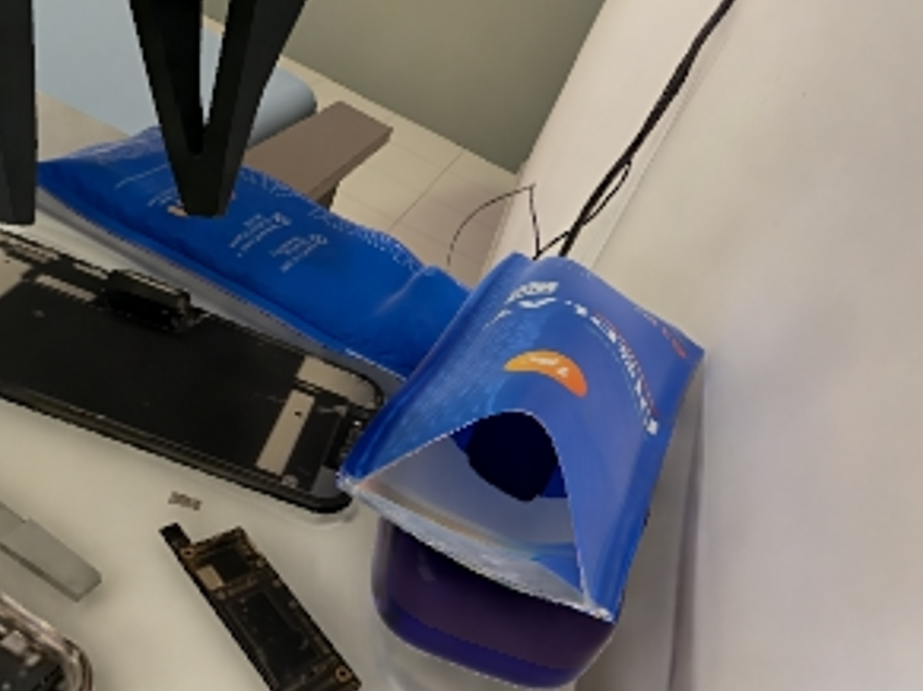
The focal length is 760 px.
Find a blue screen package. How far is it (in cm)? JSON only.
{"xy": [578, 350], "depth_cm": 19.1}
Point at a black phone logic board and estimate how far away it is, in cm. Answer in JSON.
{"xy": [261, 629], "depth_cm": 18.7}
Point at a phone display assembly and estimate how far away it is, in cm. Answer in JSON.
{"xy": [239, 432], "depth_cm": 23.5}
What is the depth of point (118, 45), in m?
1.092
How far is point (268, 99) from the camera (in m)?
1.179
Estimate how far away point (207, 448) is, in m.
0.224
